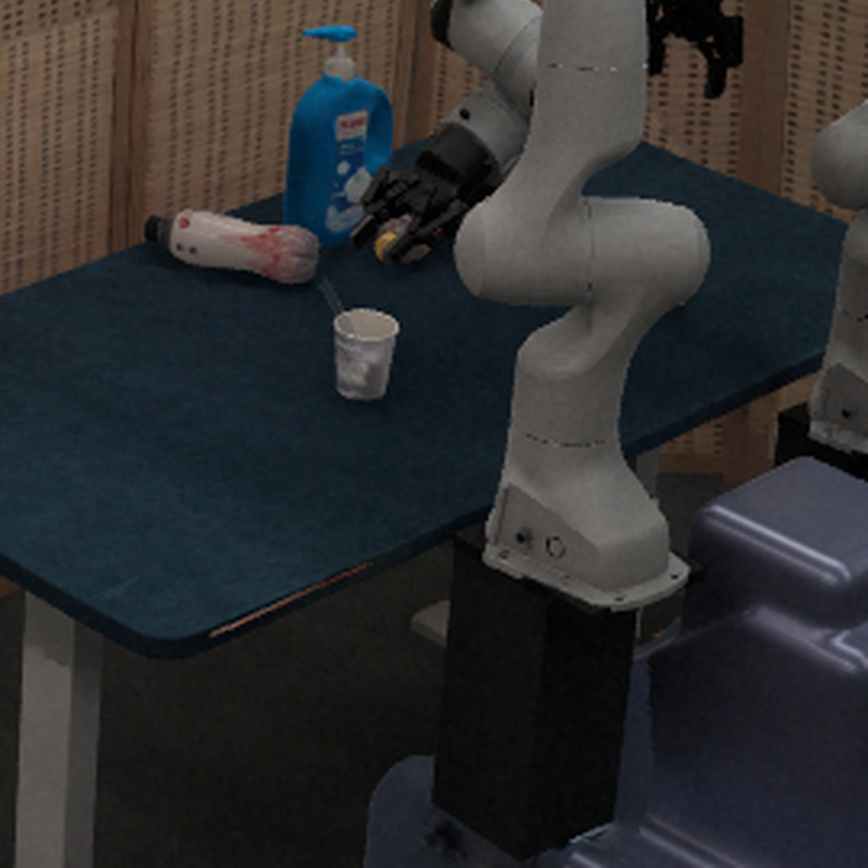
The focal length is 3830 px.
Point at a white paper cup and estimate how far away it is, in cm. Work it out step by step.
Position in the image: (364, 364)
Endpoints: (366, 312), (366, 397)
Size in pixels = 397 - 312 = 85 px
True size ≈ 10.0 cm
Depth = focal length × true size / size in pixels = 3830 × 10.0 / 85 = 450.6 cm
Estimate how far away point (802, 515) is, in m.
4.04
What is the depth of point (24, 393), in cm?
429.8
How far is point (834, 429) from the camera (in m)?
4.26
